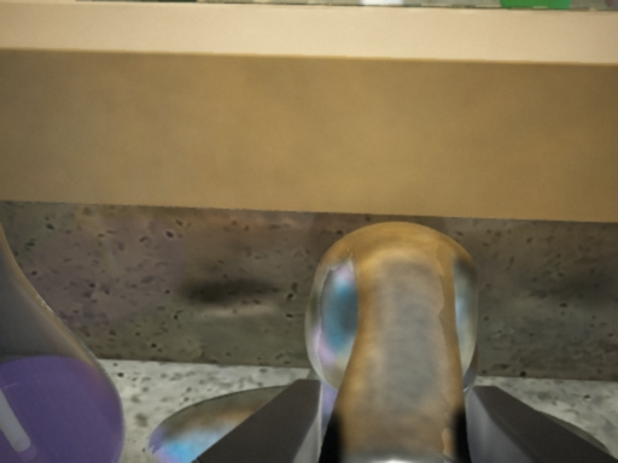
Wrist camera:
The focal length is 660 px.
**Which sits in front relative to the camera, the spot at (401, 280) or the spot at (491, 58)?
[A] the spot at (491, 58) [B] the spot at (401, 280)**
B

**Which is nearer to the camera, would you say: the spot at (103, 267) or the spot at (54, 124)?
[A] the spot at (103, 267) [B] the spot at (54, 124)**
B

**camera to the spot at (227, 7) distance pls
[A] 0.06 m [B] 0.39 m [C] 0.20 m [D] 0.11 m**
C

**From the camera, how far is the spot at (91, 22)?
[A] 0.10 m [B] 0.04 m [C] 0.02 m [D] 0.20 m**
D

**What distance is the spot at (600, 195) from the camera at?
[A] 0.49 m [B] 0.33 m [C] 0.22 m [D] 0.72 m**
C

